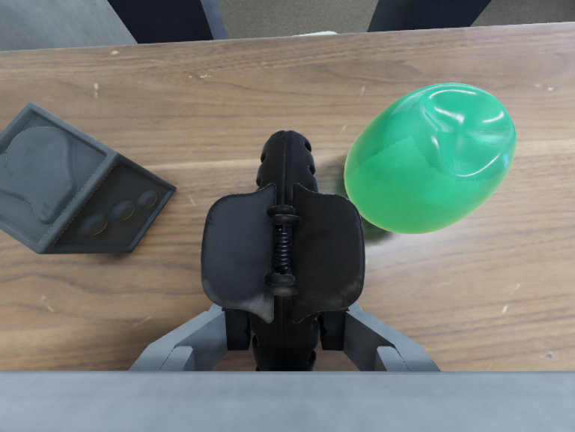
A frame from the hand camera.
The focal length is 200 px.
Q1. What's the depth to the dark gray block at (54, 162)?
A1. It's roughly 92 mm from the lens.

Q2. The green ball at (441, 160) is how far from the camera?
A2. The green ball at (441, 160) sits about 71 mm away.

Q3. Figure out whether pixel (181, 261) or pixel (333, 27) is nearer the camera.
A3. I'd say pixel (181, 261).

Q4. Which of the two, pixel (498, 39) or pixel (81, 400), is further from the camera?
A4. The more distant is pixel (498, 39).

Q5. If I drew a straight line from the dark gray block at (54, 162) to pixel (181, 261), how long would it be?
A5. 79 mm

Q6. Estimate depth: pixel (522, 187).
A6. That's 148 mm.

